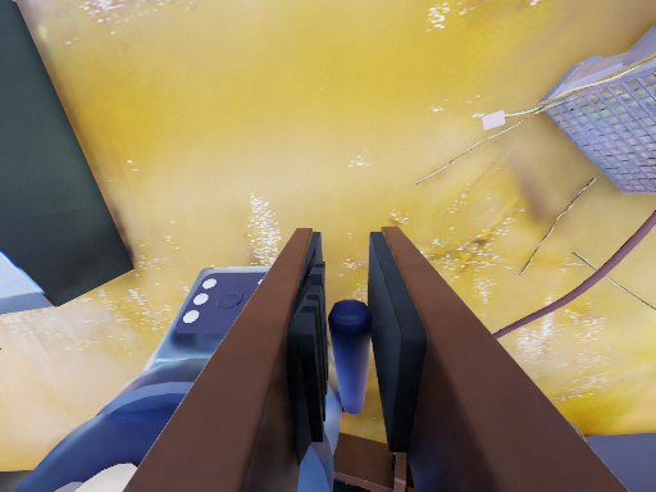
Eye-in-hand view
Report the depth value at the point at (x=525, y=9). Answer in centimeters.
around 14.8 cm
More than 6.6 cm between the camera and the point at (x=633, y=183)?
yes
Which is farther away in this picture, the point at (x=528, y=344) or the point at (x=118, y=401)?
the point at (x=528, y=344)
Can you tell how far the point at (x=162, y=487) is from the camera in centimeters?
around 1.7 cm
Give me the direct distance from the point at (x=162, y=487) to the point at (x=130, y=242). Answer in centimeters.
around 24.2 cm
